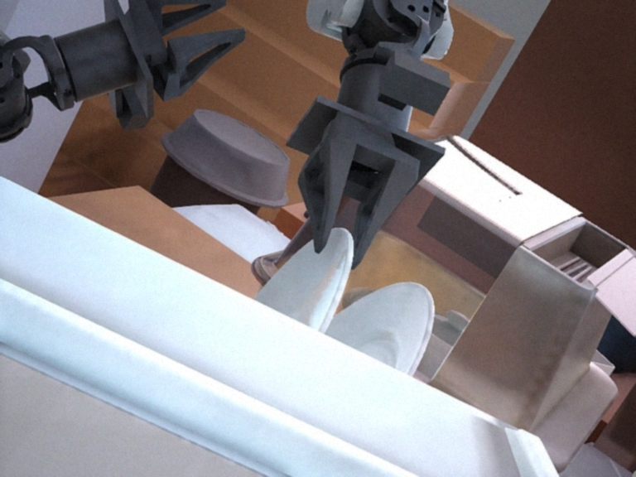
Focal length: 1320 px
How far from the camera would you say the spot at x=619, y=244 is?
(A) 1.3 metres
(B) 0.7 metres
(A) 1.3 metres

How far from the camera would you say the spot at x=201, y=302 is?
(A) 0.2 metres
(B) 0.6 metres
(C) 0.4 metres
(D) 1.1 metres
(B) 0.6 metres

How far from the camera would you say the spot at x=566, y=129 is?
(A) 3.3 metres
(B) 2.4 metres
(B) 2.4 metres

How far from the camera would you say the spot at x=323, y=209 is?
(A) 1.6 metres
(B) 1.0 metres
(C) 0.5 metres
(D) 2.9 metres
(B) 1.0 metres

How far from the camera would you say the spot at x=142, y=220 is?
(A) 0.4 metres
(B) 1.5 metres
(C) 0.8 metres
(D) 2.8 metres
(B) 1.5 metres

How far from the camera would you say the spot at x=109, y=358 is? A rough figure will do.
0.5 metres

